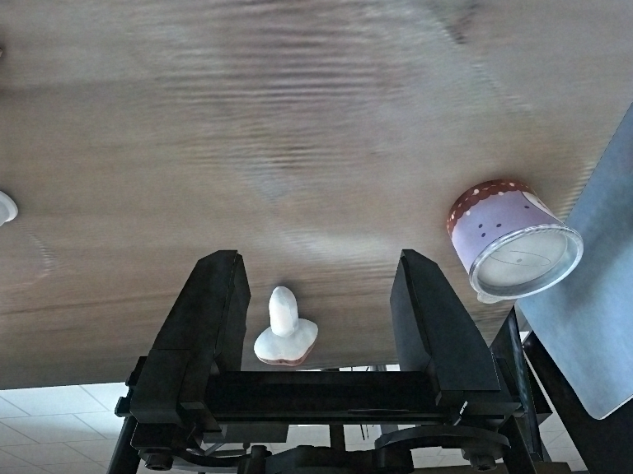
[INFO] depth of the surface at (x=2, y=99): 18.6 cm
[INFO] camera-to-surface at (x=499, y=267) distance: 22.9 cm
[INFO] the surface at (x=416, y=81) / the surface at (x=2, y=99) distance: 22.8 cm
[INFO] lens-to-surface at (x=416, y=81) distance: 19.0 cm
